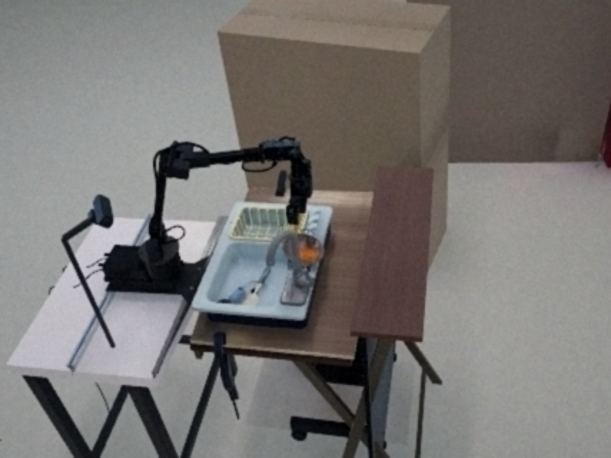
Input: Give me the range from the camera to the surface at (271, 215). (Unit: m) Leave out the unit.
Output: 1.74
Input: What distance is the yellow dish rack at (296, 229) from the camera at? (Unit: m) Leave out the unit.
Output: 1.67
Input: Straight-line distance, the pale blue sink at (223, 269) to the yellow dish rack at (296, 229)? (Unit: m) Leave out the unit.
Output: 0.21
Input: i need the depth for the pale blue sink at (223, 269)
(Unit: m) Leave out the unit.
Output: 1.62
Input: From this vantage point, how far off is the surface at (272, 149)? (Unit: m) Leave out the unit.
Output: 1.45
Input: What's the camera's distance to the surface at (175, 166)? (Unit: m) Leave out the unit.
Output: 1.43
